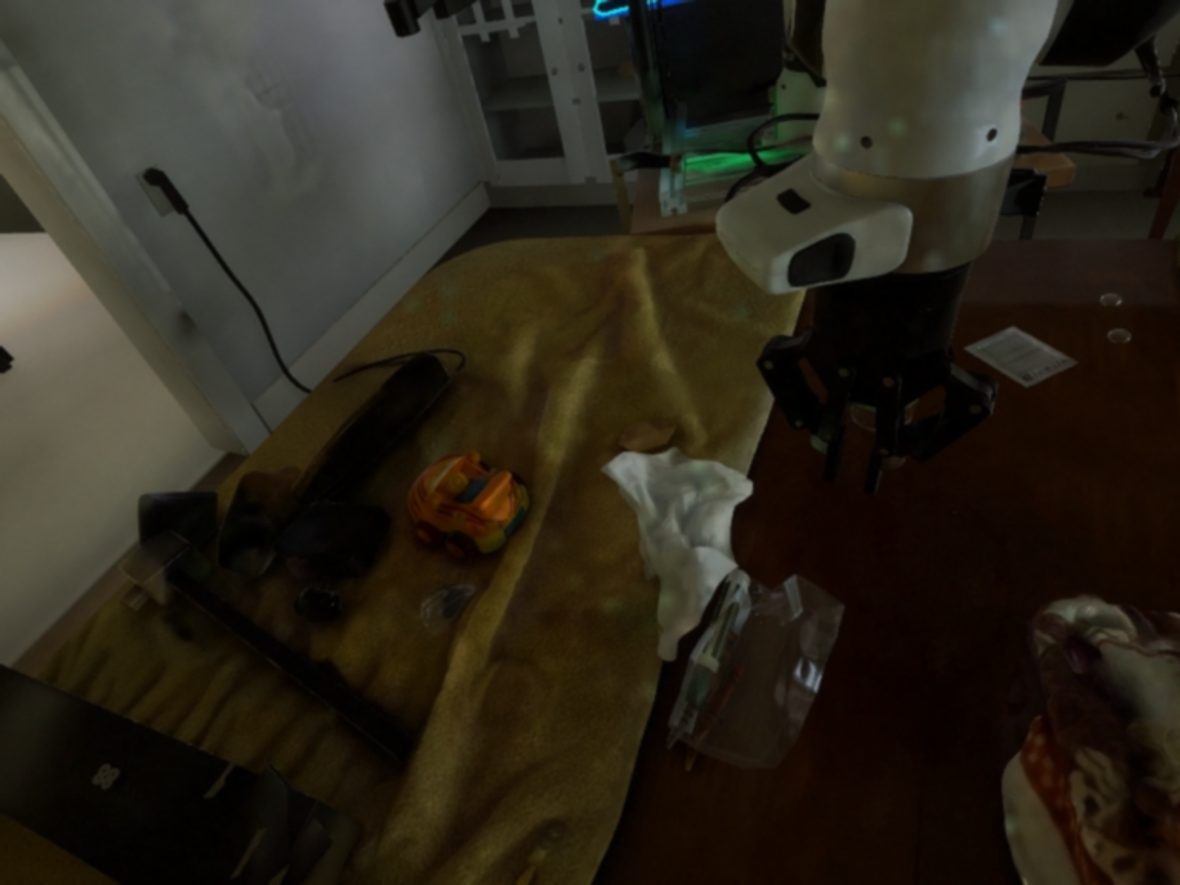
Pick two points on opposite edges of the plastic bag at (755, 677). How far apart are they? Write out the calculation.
True size ~ 9.1 cm
Opposite edges: (690, 654), (813, 699)
Size in the image = sqrt((813 - 690)**2 + (699 - 654)**2) = 131 px
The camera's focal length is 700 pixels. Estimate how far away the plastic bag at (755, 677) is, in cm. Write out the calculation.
Depth = focal length * true size / size in the image = 700 * 9.1 / 131 = 48.6 cm
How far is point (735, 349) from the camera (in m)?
0.802
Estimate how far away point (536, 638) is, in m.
0.574
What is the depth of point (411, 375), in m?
0.817
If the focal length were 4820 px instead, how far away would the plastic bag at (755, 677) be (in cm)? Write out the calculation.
Depth = focal length * true size / size in the image = 4820 * 9.1 / 131 = 334.8 cm
